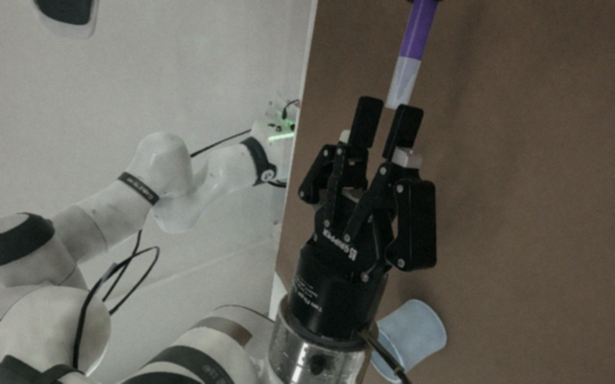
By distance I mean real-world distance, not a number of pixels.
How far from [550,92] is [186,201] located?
700mm

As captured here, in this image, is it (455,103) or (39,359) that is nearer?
(39,359)

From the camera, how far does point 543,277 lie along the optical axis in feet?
1.256

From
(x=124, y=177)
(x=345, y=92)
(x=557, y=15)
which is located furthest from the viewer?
(x=124, y=177)

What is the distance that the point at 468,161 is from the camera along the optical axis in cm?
41.9

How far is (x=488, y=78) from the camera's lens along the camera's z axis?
1.215 ft

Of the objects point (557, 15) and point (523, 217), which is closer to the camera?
point (557, 15)

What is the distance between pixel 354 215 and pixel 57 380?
287mm

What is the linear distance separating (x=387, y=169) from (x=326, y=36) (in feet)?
1.344

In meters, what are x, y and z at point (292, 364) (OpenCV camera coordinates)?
(-0.012, 0.134, 0.276)

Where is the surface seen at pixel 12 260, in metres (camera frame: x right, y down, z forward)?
(-0.401, 0.094, 0.484)

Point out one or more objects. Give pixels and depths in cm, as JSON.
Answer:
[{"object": "purple pen", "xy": [418, 34], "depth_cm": 23.0}]

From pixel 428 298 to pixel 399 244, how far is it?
368mm

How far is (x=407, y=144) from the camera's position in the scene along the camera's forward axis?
9.89 inches

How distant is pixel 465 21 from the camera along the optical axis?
1.225 feet

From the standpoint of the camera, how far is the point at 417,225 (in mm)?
224

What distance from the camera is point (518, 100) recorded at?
35.2 cm

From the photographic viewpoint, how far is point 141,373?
0.910 ft
